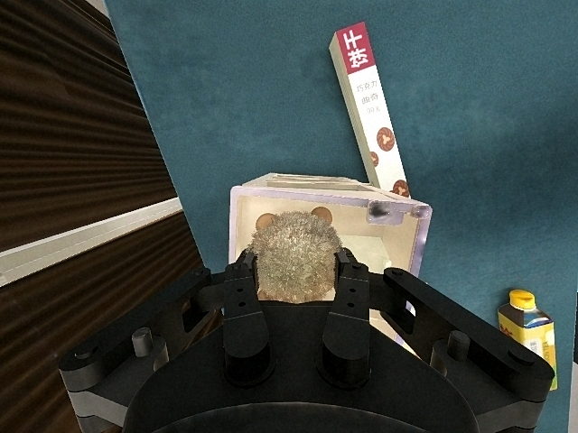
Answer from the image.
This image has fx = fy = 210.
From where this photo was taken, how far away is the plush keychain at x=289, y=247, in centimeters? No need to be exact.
12 cm
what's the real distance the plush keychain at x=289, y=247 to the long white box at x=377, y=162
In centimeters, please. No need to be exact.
26 cm
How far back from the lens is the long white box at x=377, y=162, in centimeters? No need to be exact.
32 cm
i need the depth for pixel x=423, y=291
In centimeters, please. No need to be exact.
9 cm
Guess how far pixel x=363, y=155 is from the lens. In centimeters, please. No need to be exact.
35 cm
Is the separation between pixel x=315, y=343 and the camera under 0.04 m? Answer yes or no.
No
